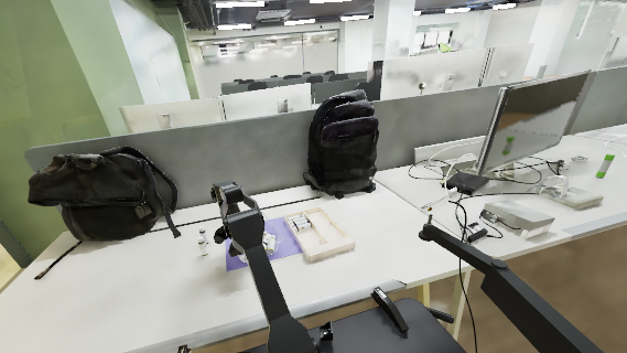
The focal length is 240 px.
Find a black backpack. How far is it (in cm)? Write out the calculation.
Location: (105, 190)
Edge pixels: (81, 154), (108, 241)
Size in pixels = √((108 − 81)² + (241 − 154)²) = 91 px
Physical size ≈ 36.6 cm
Distance from the camera = focal length × physical size ÷ size in pixels = 240 × 36.6 ÷ 91 = 96.5 cm
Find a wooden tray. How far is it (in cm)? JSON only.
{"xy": [328, 236], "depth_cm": 92.7}
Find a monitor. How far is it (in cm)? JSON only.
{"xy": [541, 125], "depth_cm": 112.2}
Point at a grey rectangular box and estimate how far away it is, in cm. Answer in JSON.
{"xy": [523, 216], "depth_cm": 82.2}
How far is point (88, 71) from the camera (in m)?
1.614
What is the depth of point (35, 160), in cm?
100.3
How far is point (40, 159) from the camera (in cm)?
100.5
